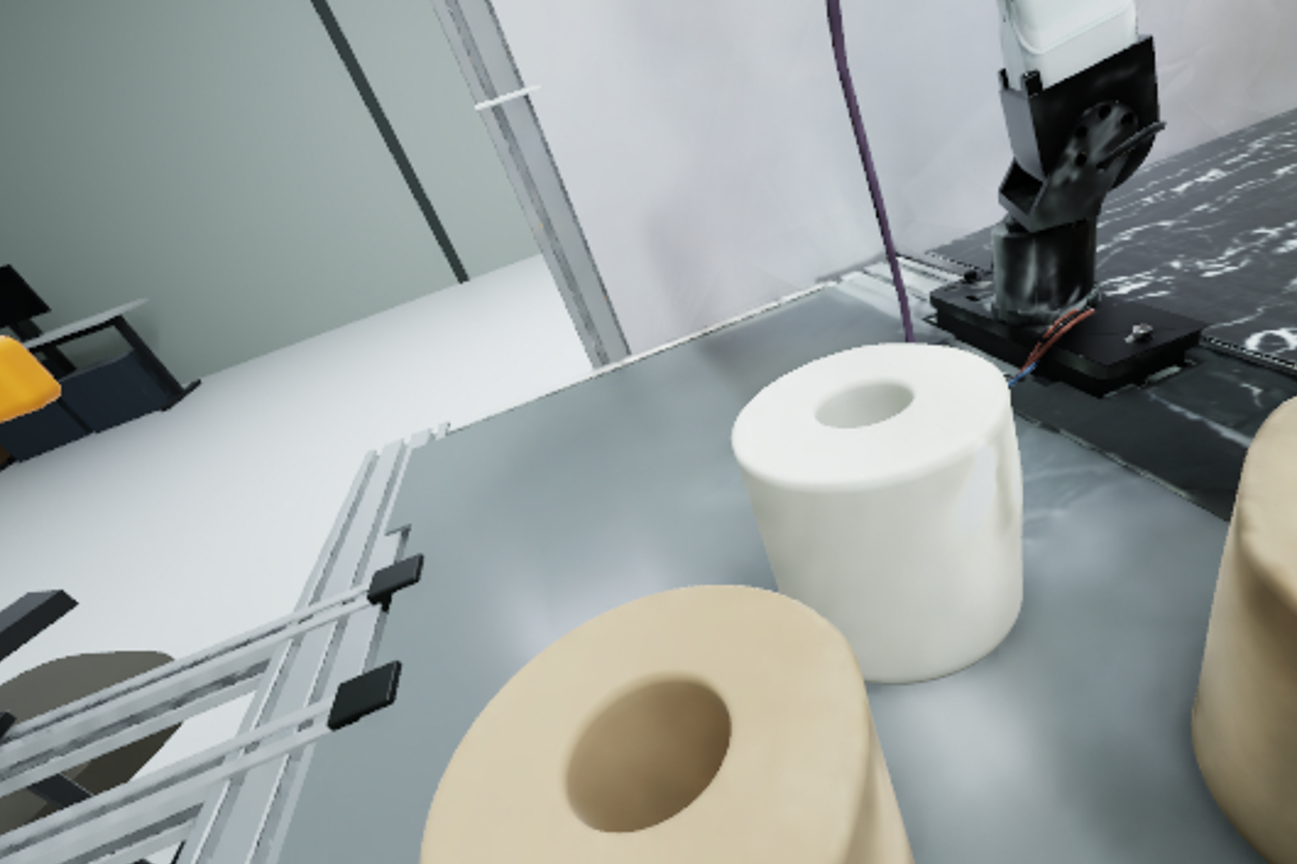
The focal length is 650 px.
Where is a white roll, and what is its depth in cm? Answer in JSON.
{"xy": [877, 441], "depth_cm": 21.9}
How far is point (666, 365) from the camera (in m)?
0.63
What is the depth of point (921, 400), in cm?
23.3
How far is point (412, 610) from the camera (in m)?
0.41
